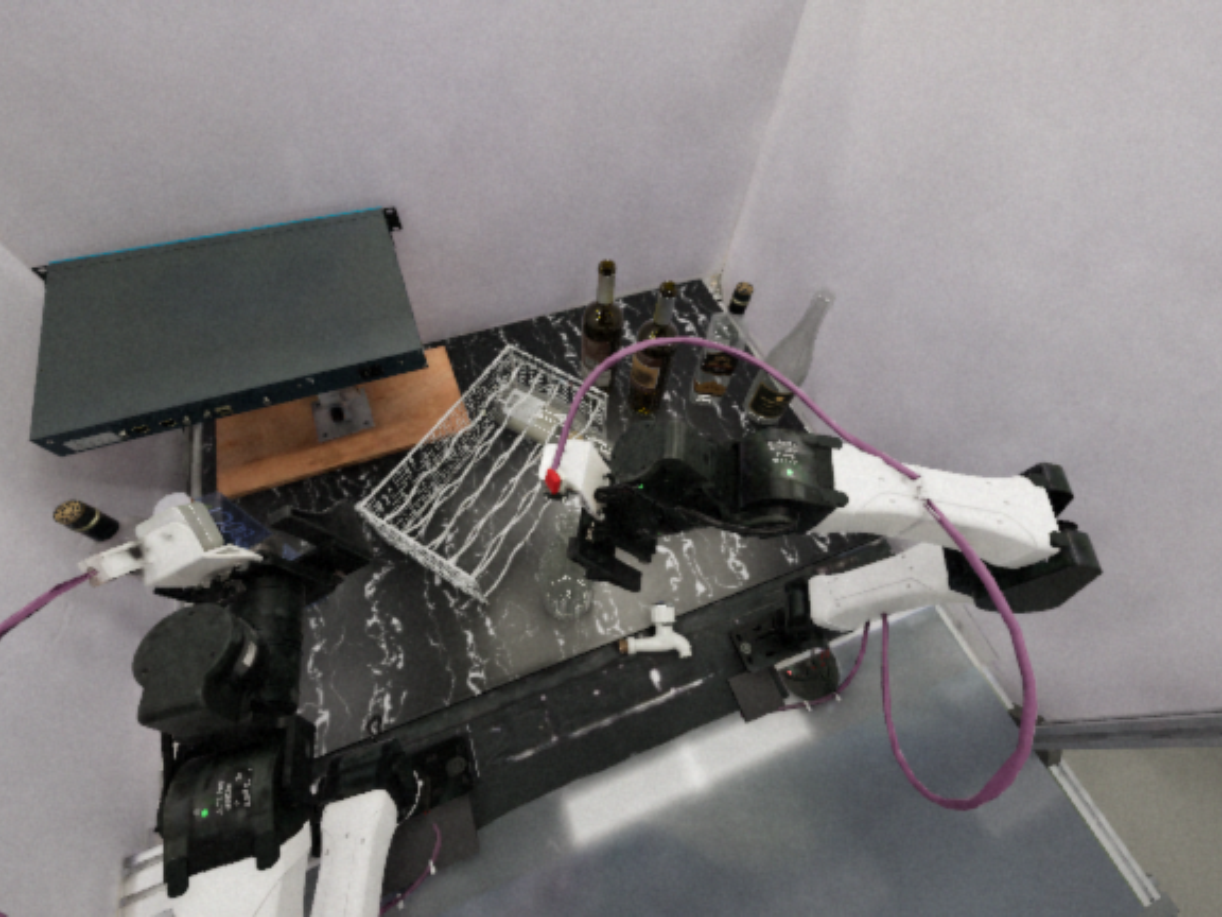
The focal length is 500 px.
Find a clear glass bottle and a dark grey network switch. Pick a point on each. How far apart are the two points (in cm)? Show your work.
Clear glass bottle: pixel (783, 357), depth ≈ 86.0 cm
Dark grey network switch: pixel (334, 310), depth ≈ 67.7 cm
Gap across the image ≈ 67.9 cm
Depth gap = 86.0 − 67.7 = 18.3 cm
Distance = √(gap across the image² + depth gap²) = √(67.9² + 18.3²) = 70.3 cm
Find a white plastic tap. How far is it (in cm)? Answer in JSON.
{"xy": [673, 639], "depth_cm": 75.8}
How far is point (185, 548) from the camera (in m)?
0.364
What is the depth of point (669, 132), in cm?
87.4
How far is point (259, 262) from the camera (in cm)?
70.4
